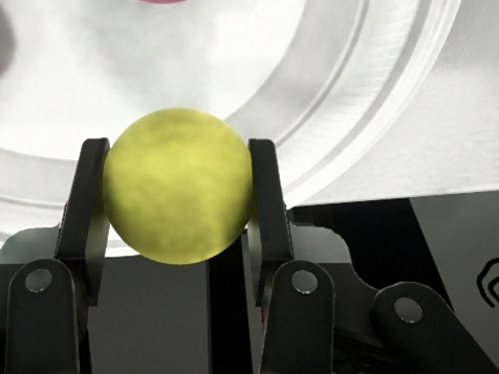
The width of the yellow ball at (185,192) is 1.4 inches.
